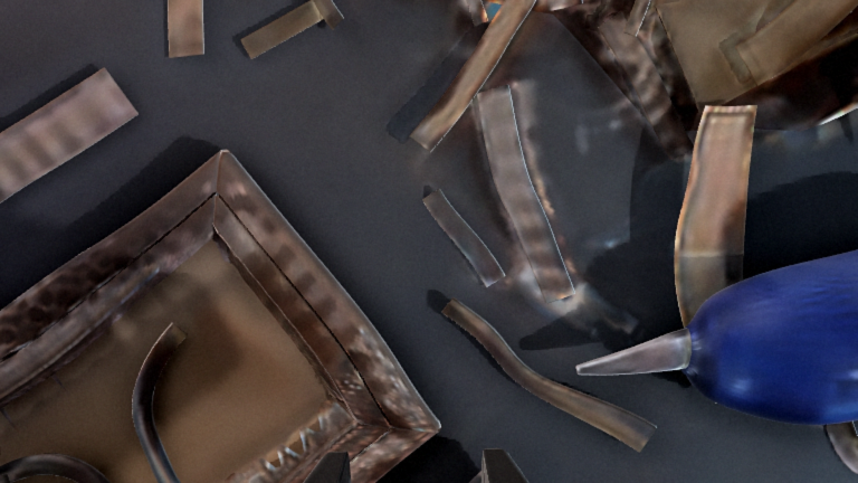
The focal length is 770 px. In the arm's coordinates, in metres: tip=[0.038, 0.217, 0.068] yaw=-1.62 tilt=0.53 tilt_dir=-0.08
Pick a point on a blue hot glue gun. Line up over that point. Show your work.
Blue hot glue gun: at (795, 360)
Going straight down, the gripper lands at: (415, 431)
Gap right in the image ≈ 0.065 m
Gap up in the image ≈ 0.013 m
Image right, in the arm's axes = (cos(yaw), sin(yaw)) = (cos(-1.62), sin(-1.62)) = (-0.049, -0.999)
Image up, in the arm's axes = (-sin(yaw), cos(yaw)) = (0.999, -0.049)
Move = gap right * image right + gap up * image up = 0.065 * (-0.049, -0.999) + 0.013 * (0.999, -0.049) = (0.010, -0.066) m
Target = tip + move = (0.038, 0.217) + (0.010, -0.066) = (0.048, 0.151) m
Length of the move = sqrt(0.010^2 + (-0.066)^2) = 0.067 m
Lined up to begin with (within 0.02 m)? 0.067 >= 0.02, so no
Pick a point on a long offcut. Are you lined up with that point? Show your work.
Long offcut: at (630, 428)
Going straight down, the gripper lands at: (415, 431)
Gap right in the image ≈ 0.041 m
Gap up in the image ≈ -0.001 m
Image right, in the arm's axes = (cos(yaw), sin(yaw)) = (cos(-1.62), sin(-1.62)) = (-0.049, -0.999)
Image up, in the arm's axes = (-sin(yaw), cos(yaw)) = (0.999, -0.049)
Move = gap right * image right + gap up * image up = 0.041 * (-0.049, -0.999) + (-0.001) * (0.999, -0.049) = (-0.003, -0.041) m
Target = tip + move = (0.038, 0.217) + (-0.003, -0.041) = (0.035, 0.176) m
Length of the move = sqrt((-0.003)^2 + (-0.041)^2) = 0.041 m
Lined up (within 0.02 m)? 0.041 >= 0.02, so no
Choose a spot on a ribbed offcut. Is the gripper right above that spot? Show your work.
Ribbed offcut: at (29, 158)
Going straight down, the gripper lands at: (415, 431)
Gap right in the image ≈ -0.076 m
Gap up in the image ≈ 0.052 m
Image right, in the arm's axes = (cos(yaw), sin(yaw)) = (cos(-1.62), sin(-1.62)) = (-0.049, -0.999)
Image up, in the arm's axes = (-sin(yaw), cos(yaw)) = (0.999, -0.049)
Move = gap right * image right + gap up * image up = -0.076 * (-0.049, -0.999) + 0.052 * (0.999, -0.049) = (0.056, 0.073) m
Target = tip + move = (0.038, 0.217) + (0.056, 0.073) = (0.094, 0.290) m
Length of the move = sqrt(0.056^2 + 0.073^2) = 0.092 m
Lined up (within 0.02 m)? 0.092 >= 0.02, so no
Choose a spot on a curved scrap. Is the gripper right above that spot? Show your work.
Curved scrap: at (20, 467)
Going straight down, the gripper lands at: (415, 431)
Gap right in the image ≈ -0.075 m
Gap up in the image ≈ -0.007 m
Image right, in the arm's axes = (cos(yaw), sin(yaw)) = (cos(-1.62), sin(-1.62)) = (-0.049, -0.999)
Image up, in the arm's axes = (-sin(yaw), cos(yaw)) = (0.999, -0.049)
Move = gap right * image right + gap up * image up = -0.075 * (-0.049, -0.999) + (-0.007) * (0.999, -0.049) = (-0.003, 0.075) m
Target = tip + move = (0.038, 0.217) + (-0.003, 0.075) = (0.035, 0.292) m
Length of the move = sqrt((-0.003)^2 + 0.075^2) = 0.075 m
Lined up (within 0.02 m)? 0.075 >= 0.02, so no
